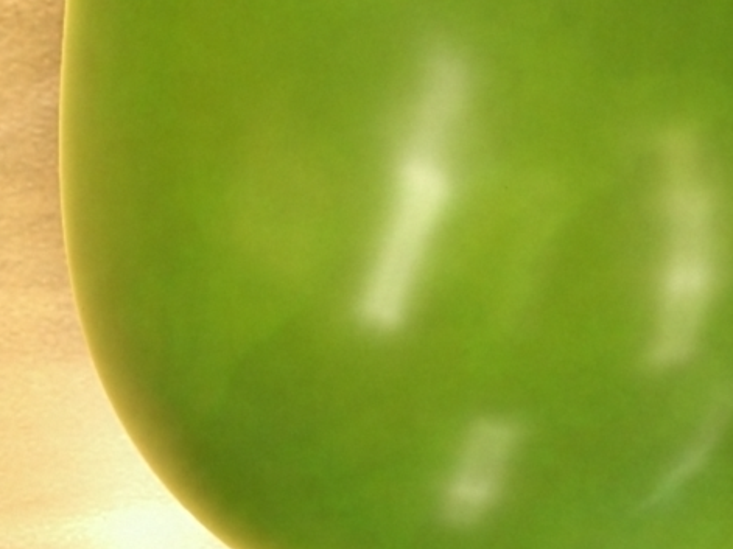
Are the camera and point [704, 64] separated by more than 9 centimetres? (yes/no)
yes

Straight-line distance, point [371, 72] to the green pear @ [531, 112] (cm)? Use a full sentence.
The segment joining point [371, 72] and the green pear @ [531, 112] has a length of 1.0 centimetres.

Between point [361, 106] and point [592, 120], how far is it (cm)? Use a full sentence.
The direct distance between point [592, 120] and point [361, 106] works out to 1.3 centimetres.

